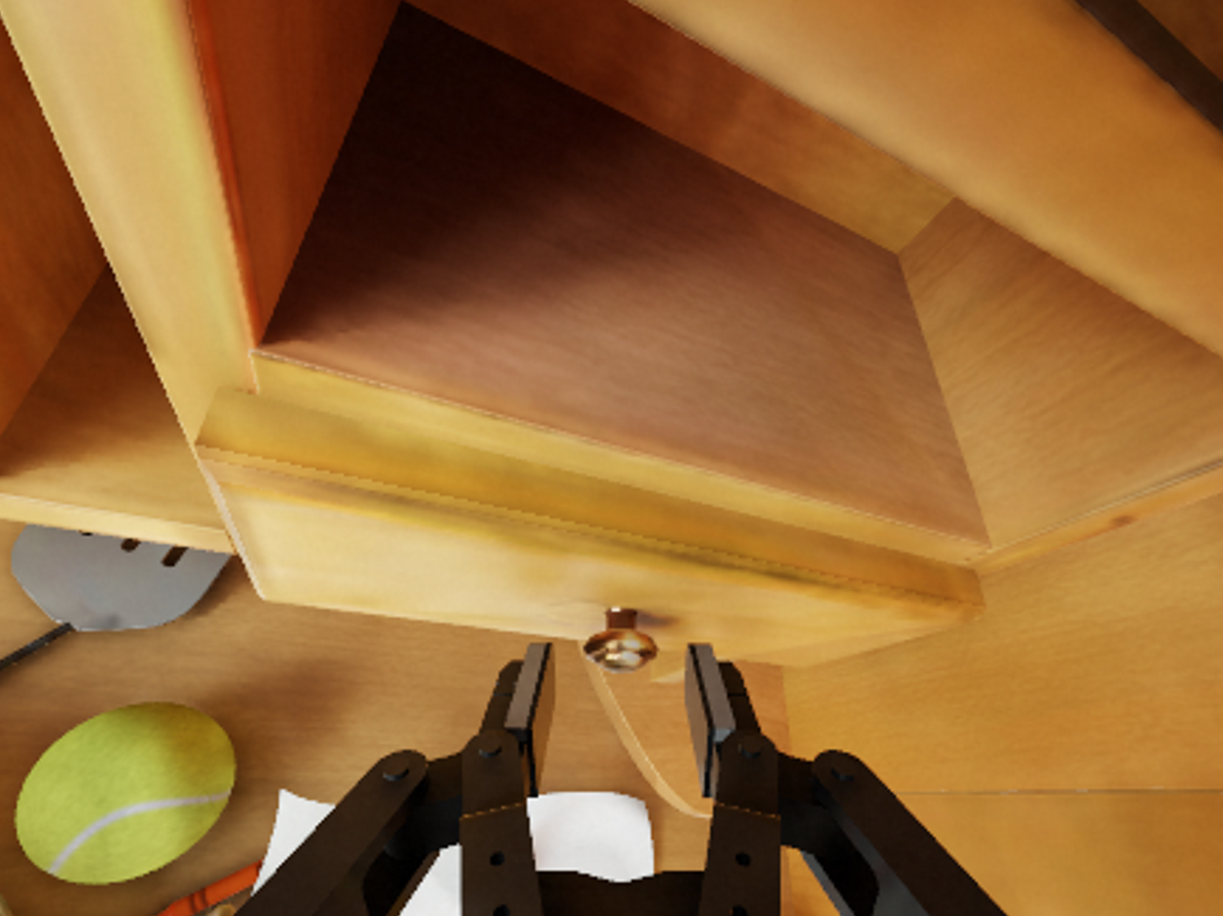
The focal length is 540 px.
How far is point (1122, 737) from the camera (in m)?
0.215
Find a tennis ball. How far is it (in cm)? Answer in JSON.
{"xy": [119, 807], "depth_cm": 19.5}
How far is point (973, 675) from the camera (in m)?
0.273
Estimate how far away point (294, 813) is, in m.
0.212
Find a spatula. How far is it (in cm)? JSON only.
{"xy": [91, 570], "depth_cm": 26.5}
